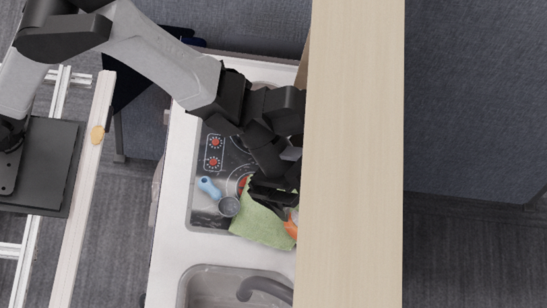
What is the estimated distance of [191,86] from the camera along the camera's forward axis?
3.633 ft

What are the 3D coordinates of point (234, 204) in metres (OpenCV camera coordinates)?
(-0.063, 0.080, 1.380)

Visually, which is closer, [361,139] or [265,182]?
[361,139]

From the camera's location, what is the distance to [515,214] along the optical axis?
85.38 inches

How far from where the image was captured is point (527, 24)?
59.04 inches

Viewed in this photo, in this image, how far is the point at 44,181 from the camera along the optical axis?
1.350 meters

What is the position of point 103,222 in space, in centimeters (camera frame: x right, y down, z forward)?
(-39.7, 16.0, 202.2)

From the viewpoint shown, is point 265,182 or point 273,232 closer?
point 265,182

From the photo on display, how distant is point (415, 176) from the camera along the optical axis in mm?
2074

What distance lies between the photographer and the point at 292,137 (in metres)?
1.453

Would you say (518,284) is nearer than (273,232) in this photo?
No

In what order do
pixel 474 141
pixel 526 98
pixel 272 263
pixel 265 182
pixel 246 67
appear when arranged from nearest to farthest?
pixel 265 182 → pixel 272 263 → pixel 246 67 → pixel 526 98 → pixel 474 141

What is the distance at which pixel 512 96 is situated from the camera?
5.623ft

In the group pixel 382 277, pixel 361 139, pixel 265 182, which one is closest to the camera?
pixel 382 277

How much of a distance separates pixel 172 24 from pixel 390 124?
0.695 m

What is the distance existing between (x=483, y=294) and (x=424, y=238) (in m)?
0.191

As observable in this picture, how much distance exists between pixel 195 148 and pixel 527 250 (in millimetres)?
1059

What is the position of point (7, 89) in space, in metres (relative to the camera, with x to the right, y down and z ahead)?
(-0.363, -0.088, 1.178)

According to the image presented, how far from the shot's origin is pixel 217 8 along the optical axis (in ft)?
4.992

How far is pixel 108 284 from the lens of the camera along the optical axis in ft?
6.434

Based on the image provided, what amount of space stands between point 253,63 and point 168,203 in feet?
0.990

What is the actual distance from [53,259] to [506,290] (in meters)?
1.065

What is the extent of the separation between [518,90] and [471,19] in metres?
0.263
